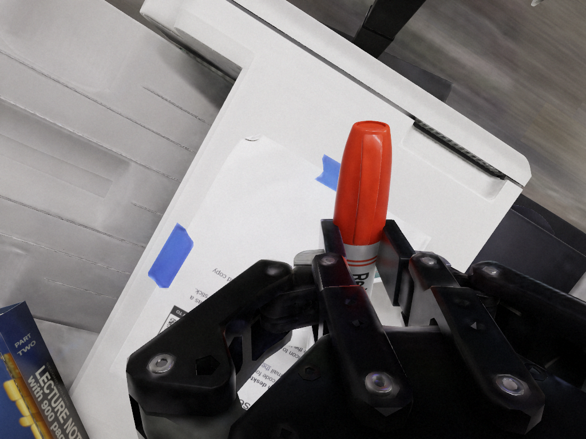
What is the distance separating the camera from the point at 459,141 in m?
0.34

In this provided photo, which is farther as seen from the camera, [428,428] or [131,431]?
[131,431]

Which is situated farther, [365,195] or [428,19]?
[428,19]

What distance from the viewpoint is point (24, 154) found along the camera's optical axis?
38.1 cm

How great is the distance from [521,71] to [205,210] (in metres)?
1.35

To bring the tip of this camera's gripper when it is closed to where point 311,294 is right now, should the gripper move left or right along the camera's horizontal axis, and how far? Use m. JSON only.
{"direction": "left", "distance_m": 0.023}

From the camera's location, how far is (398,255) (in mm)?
137

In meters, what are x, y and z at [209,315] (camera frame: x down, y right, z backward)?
(0.025, -0.022, -0.098)

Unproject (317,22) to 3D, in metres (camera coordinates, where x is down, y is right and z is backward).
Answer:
(-0.181, 0.023, -0.345)

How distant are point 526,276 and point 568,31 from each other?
155.4 centimetres

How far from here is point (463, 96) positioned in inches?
50.82

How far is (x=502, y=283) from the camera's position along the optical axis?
0.377 ft

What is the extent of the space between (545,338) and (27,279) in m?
0.48

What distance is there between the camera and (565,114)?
1.30 meters

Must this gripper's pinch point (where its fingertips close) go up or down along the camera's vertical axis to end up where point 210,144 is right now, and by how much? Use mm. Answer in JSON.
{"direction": "up", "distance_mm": 77}

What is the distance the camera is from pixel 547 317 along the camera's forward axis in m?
0.10

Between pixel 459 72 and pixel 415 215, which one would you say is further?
pixel 459 72

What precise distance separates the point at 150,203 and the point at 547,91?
140.8 cm

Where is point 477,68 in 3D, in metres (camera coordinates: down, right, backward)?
(-0.510, 0.624, -1.274)

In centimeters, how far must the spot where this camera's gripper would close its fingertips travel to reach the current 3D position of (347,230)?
1.8

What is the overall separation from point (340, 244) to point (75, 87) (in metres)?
0.35

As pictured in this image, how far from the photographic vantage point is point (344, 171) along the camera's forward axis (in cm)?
14.4

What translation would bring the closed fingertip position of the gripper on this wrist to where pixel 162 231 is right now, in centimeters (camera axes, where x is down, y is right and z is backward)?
(0.2, -15.0, -18.0)

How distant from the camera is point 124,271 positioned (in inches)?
17.77

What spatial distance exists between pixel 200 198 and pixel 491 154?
271mm

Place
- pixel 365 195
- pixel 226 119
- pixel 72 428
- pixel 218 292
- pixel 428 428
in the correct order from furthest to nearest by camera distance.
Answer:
pixel 72 428 > pixel 226 119 > pixel 365 195 > pixel 218 292 > pixel 428 428

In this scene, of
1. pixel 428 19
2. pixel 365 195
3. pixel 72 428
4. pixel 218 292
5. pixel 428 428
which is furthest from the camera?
pixel 428 19
